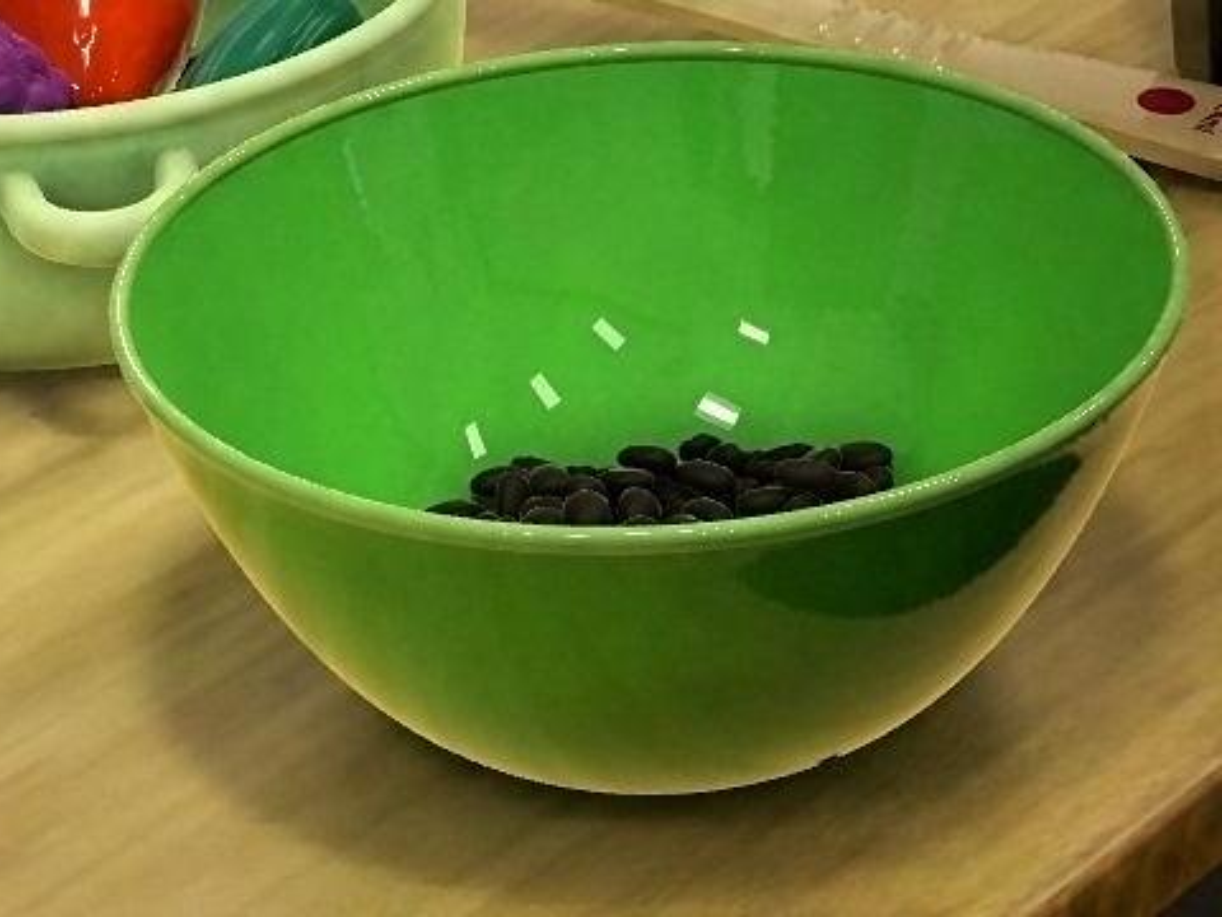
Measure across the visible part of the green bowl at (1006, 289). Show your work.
Actual span ≈ 13.8 cm
Edge pixels: (147, 417), (1139, 417)
Apparent span = 1139 − 147 = 992 px
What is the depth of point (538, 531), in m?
0.61
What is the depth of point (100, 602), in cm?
74.5
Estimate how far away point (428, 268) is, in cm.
74.4
